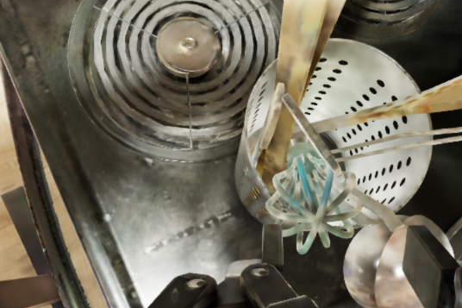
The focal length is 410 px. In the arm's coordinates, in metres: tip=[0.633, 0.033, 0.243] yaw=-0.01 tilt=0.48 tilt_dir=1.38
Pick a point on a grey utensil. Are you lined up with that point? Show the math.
Grey utensil: pixel (321, 149)
Spot straight below the gripper: (275, 247)
Offset right in the picture ≈ -0.007 m, after correcting for the viewing angle (in raw pixels, the point is right of the landing spot)
Offset up in the picture ≈ 0.040 m
Picture right, in the arm's axes = (cos(yaw), sin(yaw)) = (cos(-0.01), sin(-0.01)) = (1.000, -0.010)
Picture up, in the arm's axes = (-sin(yaw), cos(yaw)) = (0.010, 1.000)
Move = offset right × picture right + offset up × picture up = -0.007 × (1.000, -0.010) + 0.040 × (0.010, 1.000) = (-0.007, 0.040) m
Goal = tip + move = (0.633, 0.033) + (-0.007, 0.040) = (0.626, 0.073) m
Length of the move = √((-0.007)² + 0.040²) = 0.041 m
Lined up (within 0.02 m)? 0.041 ≥ 0.02, so no
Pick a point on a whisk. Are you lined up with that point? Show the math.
Whisk: pixel (309, 167)
Spot straight below the gripper: (275, 247)
Offset right in the picture ≈ 0.010 m
Offset up in the picture ≈ 0.056 m
Picture right, in the arm's axes = (cos(yaw), sin(yaw)) = (cos(-0.01), sin(-0.01)) = (1.000, -0.010)
Picture up, in the arm's axes = (-sin(yaw), cos(yaw)) = (0.010, 1.000)
Move = offset right × picture right + offset up × picture up = 0.010 × (1.000, -0.010) + 0.056 × (0.010, 1.000) = (0.011, 0.056) m
Goal = tip + move = (0.633, 0.033) + (0.011, 0.056) = (0.644, 0.089) m
Length of the move = √(0.011² + 0.056²) = 0.057 m
Lined up (within 0.02 m)? 0.057 ≥ 0.02, so no
